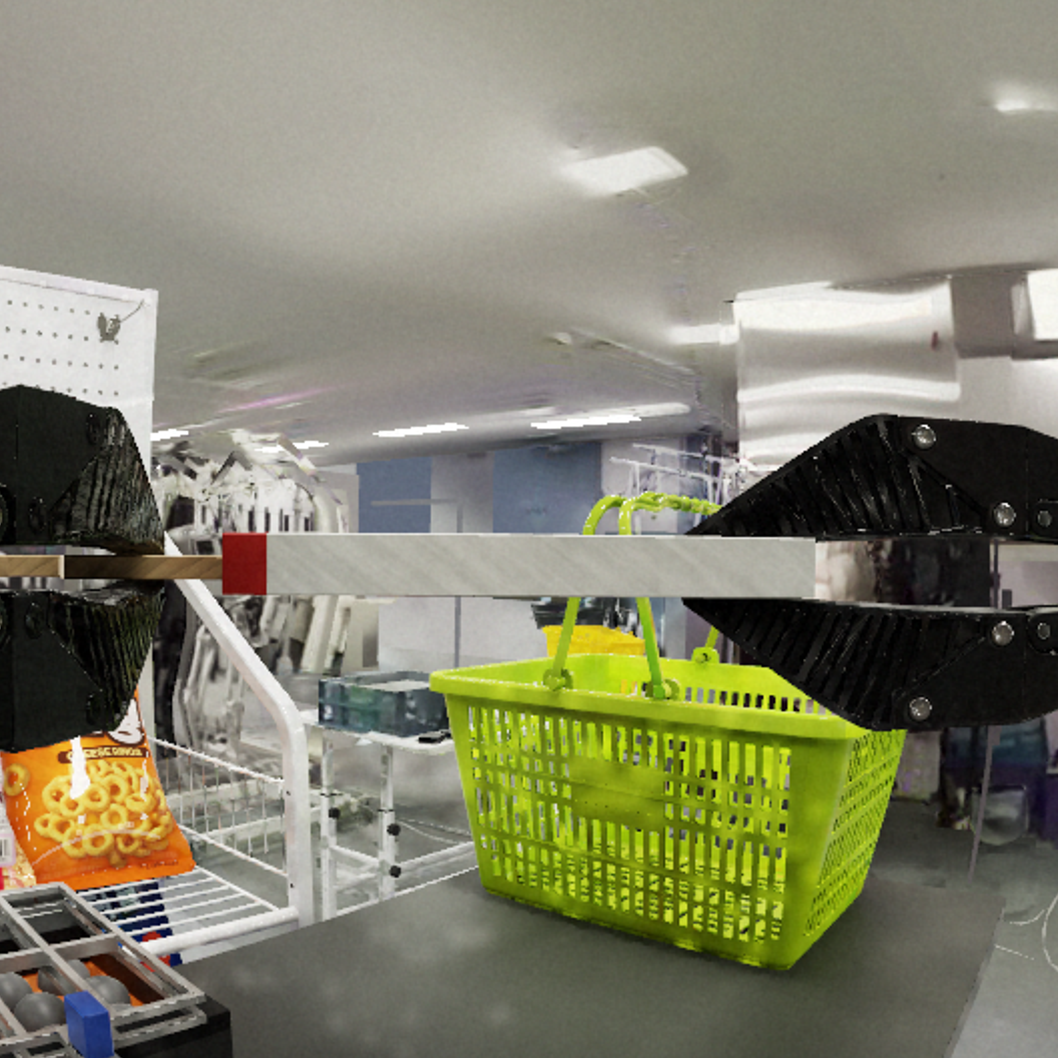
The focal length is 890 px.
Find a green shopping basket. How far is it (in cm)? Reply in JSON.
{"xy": [582, 692], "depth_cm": 59.7}
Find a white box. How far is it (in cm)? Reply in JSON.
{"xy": [321, 568], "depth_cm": 16.8}
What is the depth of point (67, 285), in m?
0.753
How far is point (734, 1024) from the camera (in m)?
0.461
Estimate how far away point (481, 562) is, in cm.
16.8
